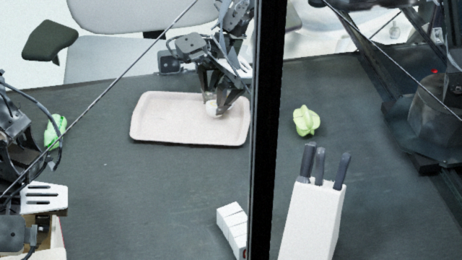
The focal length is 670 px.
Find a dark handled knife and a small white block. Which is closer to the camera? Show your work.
Dark handled knife: pixel (337, 183), depth ≈ 96.6 cm
Small white block: pixel (231, 207), depth ≈ 107.2 cm
Compare the depths: 96.6 < 107.2
Closer: dark handled knife
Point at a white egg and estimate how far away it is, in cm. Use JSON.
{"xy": [209, 110], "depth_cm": 128.0}
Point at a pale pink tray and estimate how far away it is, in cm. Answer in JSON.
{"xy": [162, 113], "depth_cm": 131.0}
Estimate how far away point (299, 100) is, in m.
1.349
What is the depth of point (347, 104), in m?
1.341
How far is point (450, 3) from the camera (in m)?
1.072
